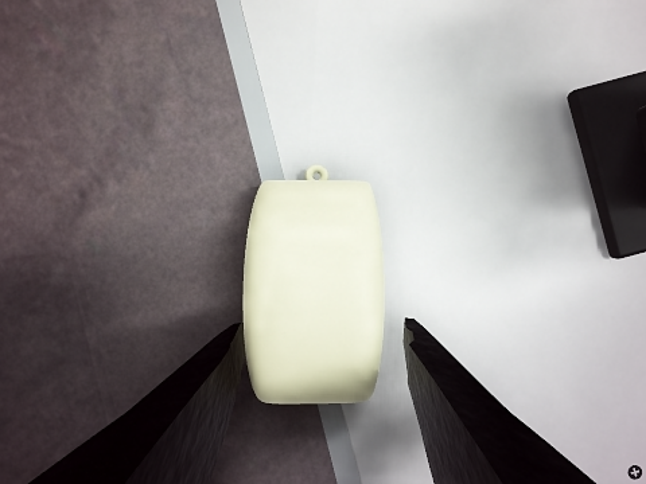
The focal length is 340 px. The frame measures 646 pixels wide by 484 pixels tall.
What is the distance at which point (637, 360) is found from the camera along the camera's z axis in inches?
4.58

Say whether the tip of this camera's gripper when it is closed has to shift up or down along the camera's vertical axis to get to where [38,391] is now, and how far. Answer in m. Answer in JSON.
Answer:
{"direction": "down", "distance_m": 0.024}

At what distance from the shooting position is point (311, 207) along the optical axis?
0.09 m

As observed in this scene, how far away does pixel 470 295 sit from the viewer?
119mm

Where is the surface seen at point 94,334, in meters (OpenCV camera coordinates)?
(-0.080, 0.032, 0.124)

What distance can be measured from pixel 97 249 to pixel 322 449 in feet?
0.35

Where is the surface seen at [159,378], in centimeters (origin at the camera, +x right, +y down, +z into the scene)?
(-5.7, 4.8, 12.3)

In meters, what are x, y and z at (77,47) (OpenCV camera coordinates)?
(-0.086, -0.069, 0.124)

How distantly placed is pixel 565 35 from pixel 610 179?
0.05 meters

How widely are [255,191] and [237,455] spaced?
0.09m

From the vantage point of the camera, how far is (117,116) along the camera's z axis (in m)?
0.12

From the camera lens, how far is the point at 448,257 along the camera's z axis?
0.12 meters

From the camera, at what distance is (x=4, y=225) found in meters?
0.12

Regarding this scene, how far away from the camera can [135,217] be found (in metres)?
0.12

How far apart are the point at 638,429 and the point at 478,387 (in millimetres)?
97

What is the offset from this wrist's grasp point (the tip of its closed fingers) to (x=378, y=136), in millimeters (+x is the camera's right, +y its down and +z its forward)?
(19, -66, 16)

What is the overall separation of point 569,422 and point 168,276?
15.0 centimetres

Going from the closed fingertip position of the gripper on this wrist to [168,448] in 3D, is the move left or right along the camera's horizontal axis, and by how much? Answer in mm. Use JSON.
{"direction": "left", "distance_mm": 29}

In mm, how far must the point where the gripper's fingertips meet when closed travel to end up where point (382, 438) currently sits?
49

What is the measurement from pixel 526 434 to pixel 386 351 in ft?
0.20

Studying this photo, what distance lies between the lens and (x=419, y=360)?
8.2 centimetres

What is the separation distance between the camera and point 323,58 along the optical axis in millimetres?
121
